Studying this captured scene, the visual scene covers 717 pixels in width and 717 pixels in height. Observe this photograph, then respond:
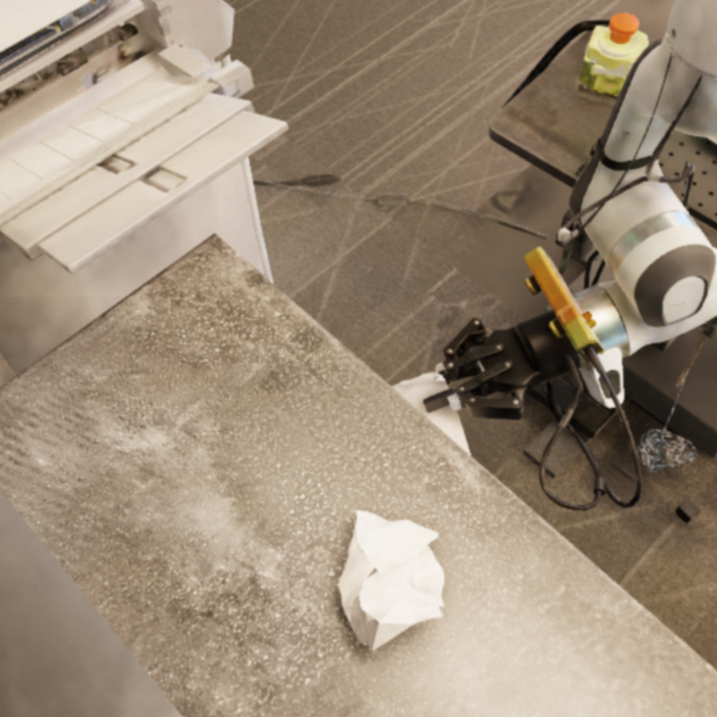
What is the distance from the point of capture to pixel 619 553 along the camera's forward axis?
1649 millimetres

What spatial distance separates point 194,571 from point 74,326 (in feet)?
2.472

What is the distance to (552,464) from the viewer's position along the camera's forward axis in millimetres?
1724

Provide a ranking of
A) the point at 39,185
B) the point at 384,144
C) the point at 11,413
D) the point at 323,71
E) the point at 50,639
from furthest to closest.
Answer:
1. the point at 323,71
2. the point at 384,144
3. the point at 39,185
4. the point at 11,413
5. the point at 50,639

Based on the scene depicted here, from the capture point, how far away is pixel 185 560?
0.782 metres

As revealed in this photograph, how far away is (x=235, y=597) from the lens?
2.505 ft

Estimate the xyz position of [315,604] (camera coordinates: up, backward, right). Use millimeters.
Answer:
(-215, -758, -37)

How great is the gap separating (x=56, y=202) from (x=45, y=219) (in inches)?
1.51

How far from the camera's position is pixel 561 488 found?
1.719m

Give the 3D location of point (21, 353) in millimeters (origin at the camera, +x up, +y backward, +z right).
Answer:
(8, -1368, -530)

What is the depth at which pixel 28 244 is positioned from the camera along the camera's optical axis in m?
0.938

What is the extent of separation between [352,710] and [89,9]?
0.868m

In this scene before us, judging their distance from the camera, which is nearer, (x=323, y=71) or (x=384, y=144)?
(x=384, y=144)

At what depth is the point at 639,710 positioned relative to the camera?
70.5cm

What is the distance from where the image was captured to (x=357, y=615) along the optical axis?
0.710 meters

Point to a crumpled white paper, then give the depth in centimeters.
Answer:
(373, 587), 71.7 centimeters

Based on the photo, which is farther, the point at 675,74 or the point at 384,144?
the point at 384,144

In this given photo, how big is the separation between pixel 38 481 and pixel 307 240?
131.1 cm
